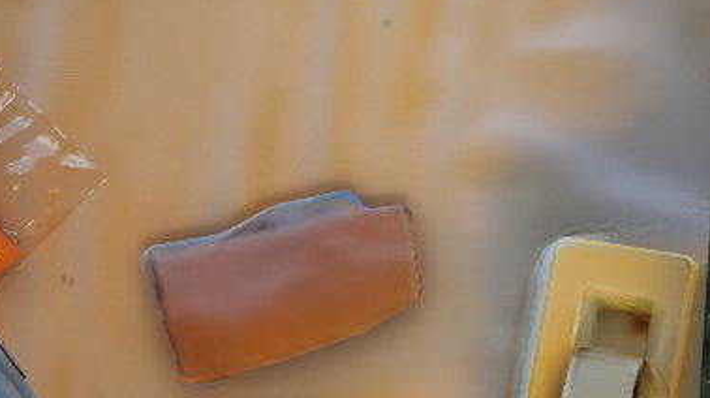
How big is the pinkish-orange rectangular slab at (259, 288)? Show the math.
Real size ≈ 10.8 cm
Edge pixels: (160, 322), (414, 237)
Apparent size = √((414 − 160)² + (322 − 237)²) = 268 px
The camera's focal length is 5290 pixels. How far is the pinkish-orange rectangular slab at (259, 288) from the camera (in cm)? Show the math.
Depth = focal length × real size ÷ apparent size = 5290 × 10.8 ÷ 268 = 213.2 cm
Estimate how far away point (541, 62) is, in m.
2.15
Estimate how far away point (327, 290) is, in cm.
212.6
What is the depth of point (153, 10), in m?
2.17
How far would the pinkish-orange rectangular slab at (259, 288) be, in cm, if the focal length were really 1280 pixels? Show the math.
Depth = focal length × real size ÷ apparent size = 1280 × 10.8 ÷ 268 = 51.6 cm
